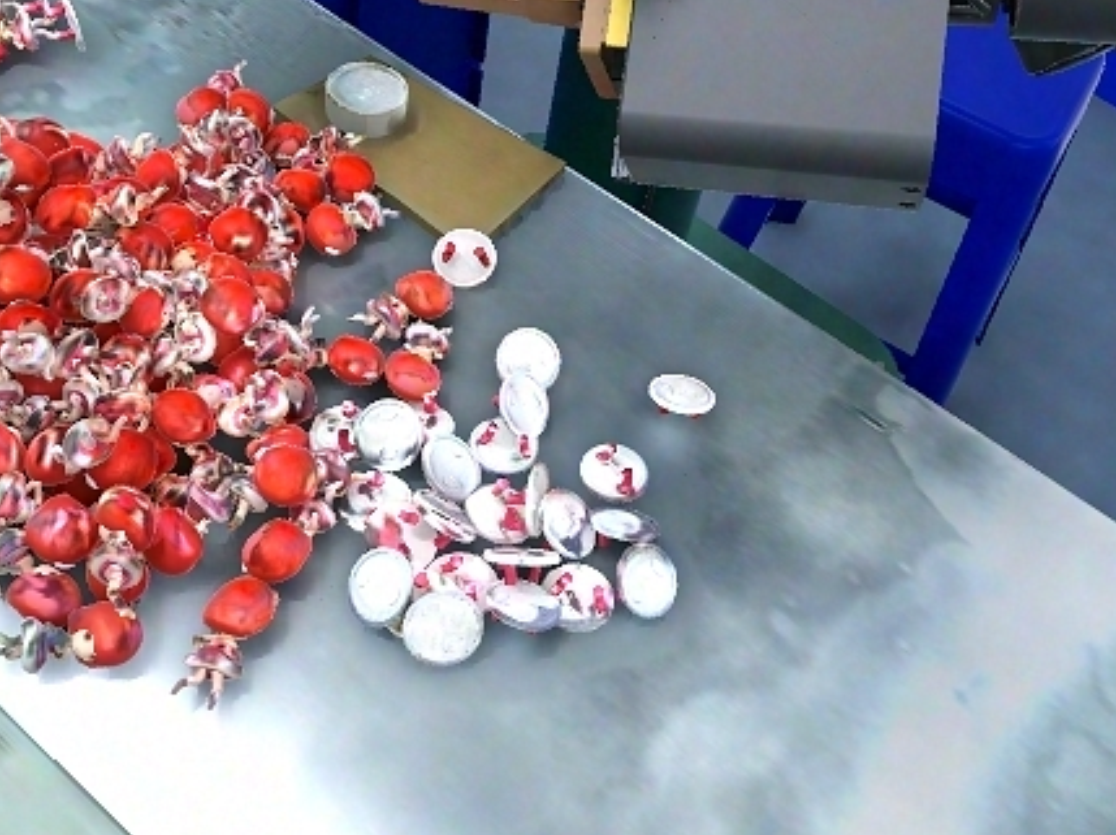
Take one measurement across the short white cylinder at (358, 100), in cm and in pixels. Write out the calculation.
True size ≈ 3.5 cm
Edges: (325, 100), (408, 100)
Size in pixels = 408 − 325 = 83 px
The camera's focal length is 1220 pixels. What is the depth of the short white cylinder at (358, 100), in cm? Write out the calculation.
Distance from the camera = focal length × true size / size in pixels = 1220 × 3.5 / 83 = 51.4 cm
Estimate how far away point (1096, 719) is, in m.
0.422
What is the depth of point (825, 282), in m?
1.648
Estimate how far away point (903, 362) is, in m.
1.332
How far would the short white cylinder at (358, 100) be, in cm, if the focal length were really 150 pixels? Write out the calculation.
Distance from the camera = focal length × true size / size in pixels = 150 × 3.5 / 83 = 6.3 cm
